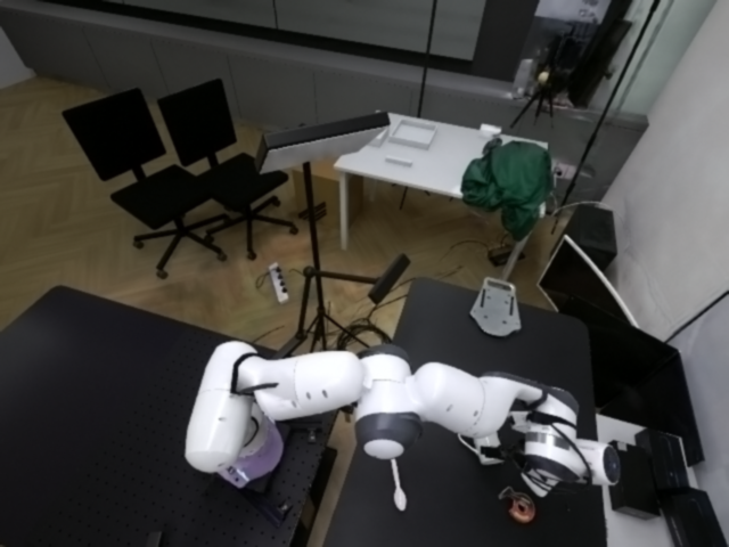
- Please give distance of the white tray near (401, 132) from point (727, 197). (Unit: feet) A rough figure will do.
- Somewhere around 6 ft.
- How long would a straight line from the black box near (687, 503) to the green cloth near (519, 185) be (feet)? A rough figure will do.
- The distance is about 5 ft.
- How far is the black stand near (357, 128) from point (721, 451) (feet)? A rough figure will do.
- Best guess: 5 ft.
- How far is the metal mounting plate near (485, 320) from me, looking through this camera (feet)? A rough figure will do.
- Maybe 5 ft.
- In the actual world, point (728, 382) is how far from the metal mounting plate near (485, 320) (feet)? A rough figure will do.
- roughly 3 ft
